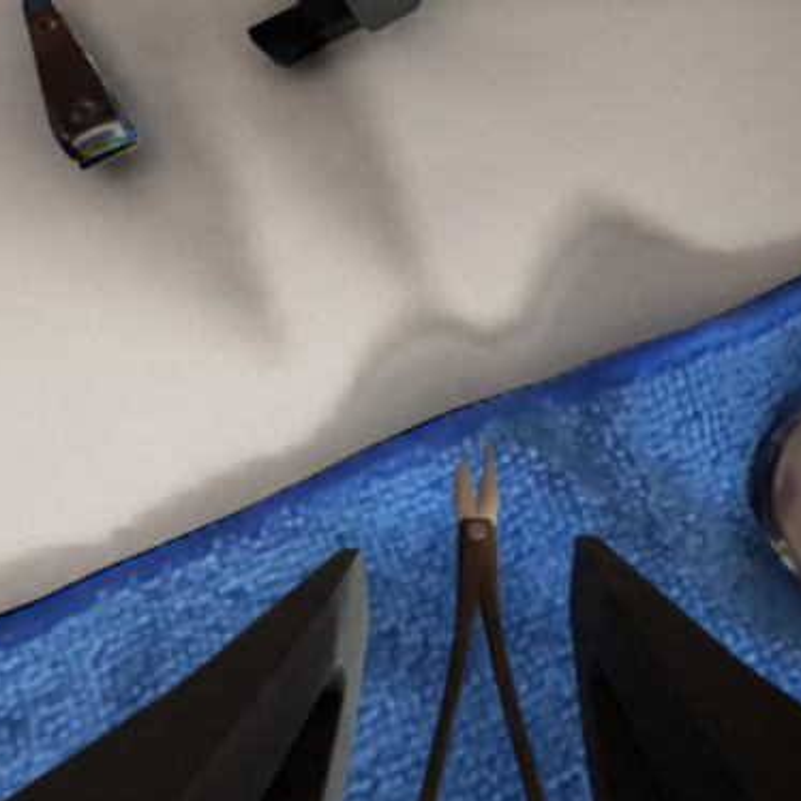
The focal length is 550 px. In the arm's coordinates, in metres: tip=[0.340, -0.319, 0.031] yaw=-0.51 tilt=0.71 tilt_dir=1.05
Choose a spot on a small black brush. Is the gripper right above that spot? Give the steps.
Small black brush: at (337, 22)
Where the gripper would land: (468, 571)
Error right in the picture ≈ -0.030 m
Error up in the picture ≈ 0.119 m
Picture right, in the arm's axes = (cos(yaw), sin(yaw)) = (cos(-0.51), sin(-0.51)) = (0.873, -0.488)
Picture up, in the arm's axes = (-sin(yaw), cos(yaw)) = (0.488, 0.873)
Move = error right * picture right + error up * picture up = -0.030 * (0.873, -0.488) + 0.119 * (0.488, 0.873) = (0.032, 0.119) m
New position = tip + move = (0.340, -0.319) + (0.032, 0.119) = (0.372, -0.200) m
Length of the move = sqrt(0.032^2 + 0.119^2) = 0.123 m
Lined up (within 0.02 m)? 0.123 >= 0.02, so no
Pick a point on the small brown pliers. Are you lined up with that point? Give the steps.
Small brown pliers: at (482, 527)
Where the gripper would land: (468, 571)
Error right in the picture ≈ 0.002 m
Error up in the picture ≈ 0.007 m
Picture right, in the arm's axes = (cos(yaw), sin(yaw)) = (cos(-0.51), sin(-0.51)) = (0.873, -0.488)
Picture up, in the arm's axes = (-sin(yaw), cos(yaw)) = (0.488, 0.873)
Move = error right * picture right + error up * picture up = 0.002 * (0.873, -0.488) + 0.007 * (0.488, 0.873) = (0.005, 0.005) m
New position = tip + move = (0.340, -0.319) + (0.005, 0.005) = (0.345, -0.314) m
Length of the move = sqrt(0.005^2 + 0.005^2) = 0.007 m
Lined up (within 0.02 m)? 0.007 < 0.02, so yes
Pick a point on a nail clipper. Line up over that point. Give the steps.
Nail clipper: at (78, 103)
Where the gripper would land: (468, 571)
Error right in the picture ≈ -0.080 m
Error up in the picture ≈ 0.093 m
Picture right, in the arm's axes = (cos(yaw), sin(yaw)) = (cos(-0.51), sin(-0.51)) = (0.873, -0.488)
Picture up, in the arm's axes = (-sin(yaw), cos(yaw)) = (0.488, 0.873)
Move = error right * picture right + error up * picture up = -0.080 * (0.873, -0.488) + 0.093 * (0.488, 0.873) = (-0.024, 0.120) m
New position = tip + move = (0.340, -0.319) + (-0.024, 0.120) = (0.316, -0.199) m
Length of the move = sqrt((-0.024)^2 + 0.120^2) = 0.122 m
Lined up to begin with (within 0.02 m)? 0.122 >= 0.02, so no
